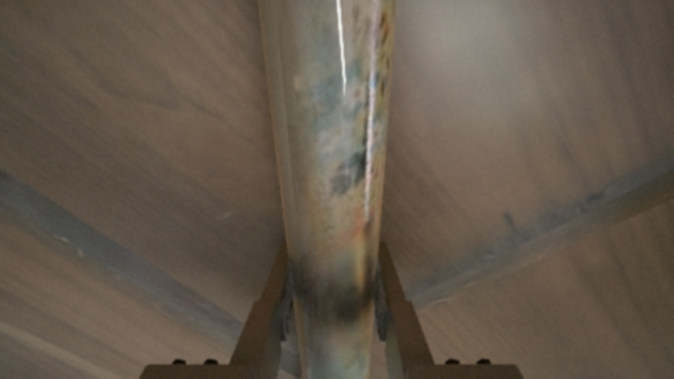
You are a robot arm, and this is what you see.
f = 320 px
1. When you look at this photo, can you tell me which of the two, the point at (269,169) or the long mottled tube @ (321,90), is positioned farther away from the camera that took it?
the point at (269,169)
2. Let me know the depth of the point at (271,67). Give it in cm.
about 8.3 centimeters
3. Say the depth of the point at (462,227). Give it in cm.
about 14.6 centimeters
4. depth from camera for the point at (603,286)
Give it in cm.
about 16.4 centimeters
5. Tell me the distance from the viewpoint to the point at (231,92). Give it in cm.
about 11.6 centimeters
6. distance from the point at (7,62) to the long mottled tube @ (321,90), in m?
about 0.117 meters
